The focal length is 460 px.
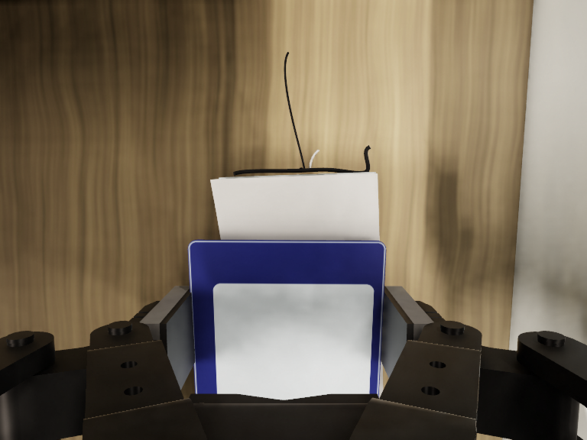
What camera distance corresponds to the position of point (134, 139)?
159 millimetres

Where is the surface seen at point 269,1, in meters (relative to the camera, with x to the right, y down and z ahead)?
(-0.008, -0.073, 0.155)

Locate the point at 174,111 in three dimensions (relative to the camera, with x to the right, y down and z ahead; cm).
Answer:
(-4.1, -3.7, 15.8)

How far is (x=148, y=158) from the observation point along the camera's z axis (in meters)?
0.160

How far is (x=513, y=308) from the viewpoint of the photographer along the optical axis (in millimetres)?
168

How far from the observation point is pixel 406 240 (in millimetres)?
165

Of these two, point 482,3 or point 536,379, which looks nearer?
point 536,379

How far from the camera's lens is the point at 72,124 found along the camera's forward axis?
6.23 inches

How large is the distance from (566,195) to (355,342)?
0.077 metres

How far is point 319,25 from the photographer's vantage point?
0.512 feet

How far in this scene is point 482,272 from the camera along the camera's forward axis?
166 millimetres

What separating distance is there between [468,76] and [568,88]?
0.032 meters

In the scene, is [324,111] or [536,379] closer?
[536,379]

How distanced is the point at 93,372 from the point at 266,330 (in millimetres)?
71

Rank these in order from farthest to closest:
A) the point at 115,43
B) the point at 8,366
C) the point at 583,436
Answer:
the point at 115,43 → the point at 583,436 → the point at 8,366

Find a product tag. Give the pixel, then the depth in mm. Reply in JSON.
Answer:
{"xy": [316, 323], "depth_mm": 134}

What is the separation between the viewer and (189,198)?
0.530ft

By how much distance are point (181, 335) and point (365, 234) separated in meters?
0.058
